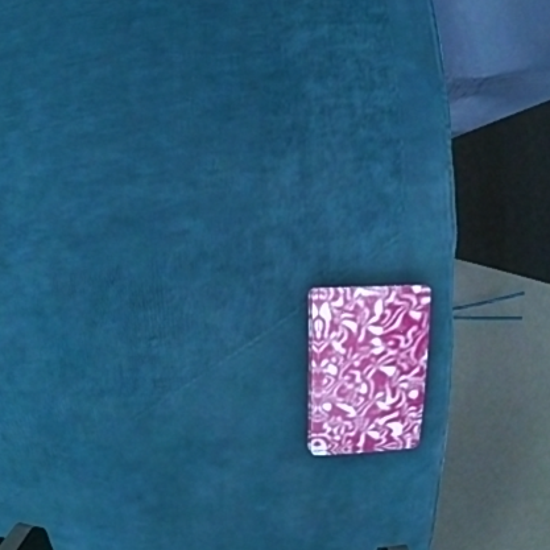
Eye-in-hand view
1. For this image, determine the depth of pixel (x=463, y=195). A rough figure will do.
0.44m
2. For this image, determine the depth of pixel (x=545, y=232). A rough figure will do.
0.29m
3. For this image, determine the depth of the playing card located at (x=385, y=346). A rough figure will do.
0.20m
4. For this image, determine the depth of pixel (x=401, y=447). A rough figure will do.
0.21m
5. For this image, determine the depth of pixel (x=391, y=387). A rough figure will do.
0.21m
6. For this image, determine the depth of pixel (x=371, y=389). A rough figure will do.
0.21m
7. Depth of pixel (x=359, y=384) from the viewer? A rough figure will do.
0.21m
